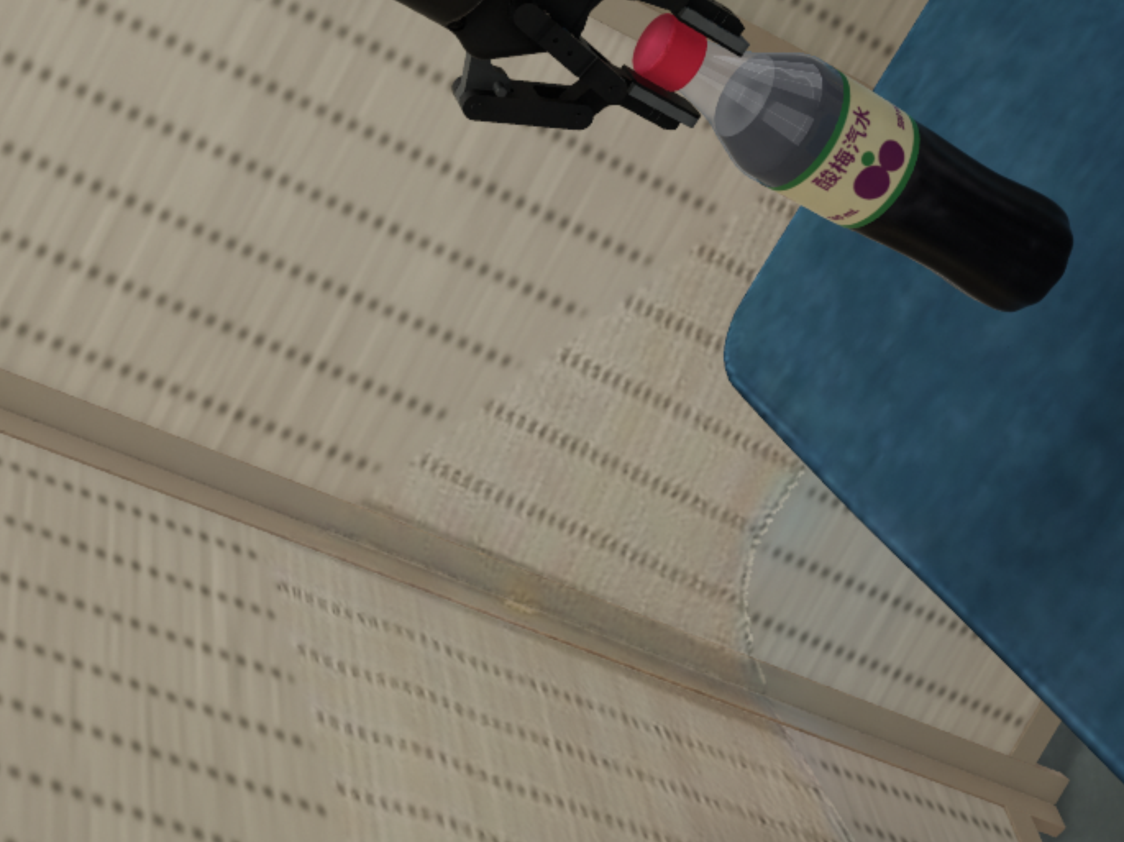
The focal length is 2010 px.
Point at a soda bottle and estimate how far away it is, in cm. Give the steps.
Location: (944, 197)
Edges: (845, 227), (909, 114)
Apparent span = √((909 - 845)² + (227 - 114)²) = 130 px
Physical span ≈ 5.9 cm
Depth = focal length × physical span / apparent span = 2010 × 5.9 / 130 = 91.2 cm
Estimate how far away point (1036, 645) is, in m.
1.014
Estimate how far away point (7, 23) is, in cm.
141.8
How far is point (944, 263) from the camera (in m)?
0.948
